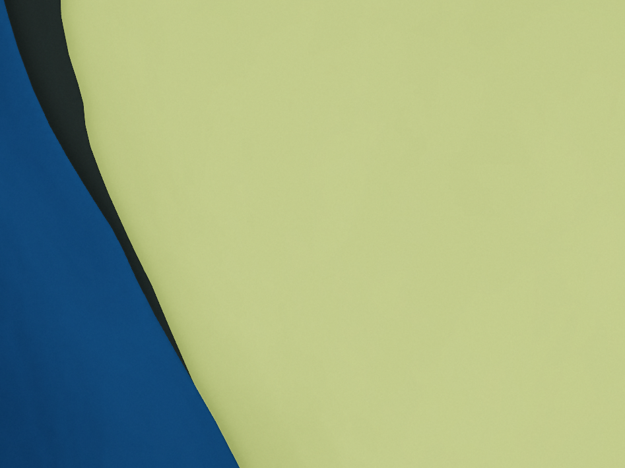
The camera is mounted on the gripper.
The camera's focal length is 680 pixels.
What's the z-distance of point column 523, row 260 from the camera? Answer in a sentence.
The camera is 21.9 centimeters from point column 523, row 260.
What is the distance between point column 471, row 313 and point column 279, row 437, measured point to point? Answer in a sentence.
The distance is about 7.1 centimeters.
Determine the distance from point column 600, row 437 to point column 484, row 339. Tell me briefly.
Looks like 5.3 centimeters.
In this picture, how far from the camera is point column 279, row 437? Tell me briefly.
Around 17.8 centimeters.
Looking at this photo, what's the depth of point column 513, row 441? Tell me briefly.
20.4 centimeters or so.
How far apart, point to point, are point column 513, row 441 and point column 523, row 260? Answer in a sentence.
It's about 5.7 centimeters.
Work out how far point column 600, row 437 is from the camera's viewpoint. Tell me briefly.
Around 21.6 centimeters.
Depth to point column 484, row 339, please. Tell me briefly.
About 20.7 centimeters.
